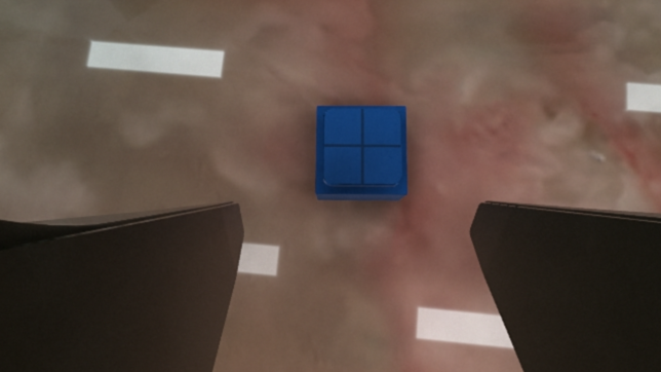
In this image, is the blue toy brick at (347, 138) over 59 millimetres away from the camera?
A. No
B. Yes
B.
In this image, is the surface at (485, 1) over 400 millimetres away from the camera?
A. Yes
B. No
B.
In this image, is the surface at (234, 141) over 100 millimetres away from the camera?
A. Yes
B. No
A.
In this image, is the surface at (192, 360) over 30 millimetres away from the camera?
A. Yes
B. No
A.
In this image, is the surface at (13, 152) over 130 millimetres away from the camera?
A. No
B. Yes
B.
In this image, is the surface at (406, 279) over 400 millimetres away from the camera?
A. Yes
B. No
B.
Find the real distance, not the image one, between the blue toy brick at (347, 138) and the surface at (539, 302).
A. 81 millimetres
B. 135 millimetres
A.
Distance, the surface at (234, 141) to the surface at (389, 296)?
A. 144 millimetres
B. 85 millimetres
B.
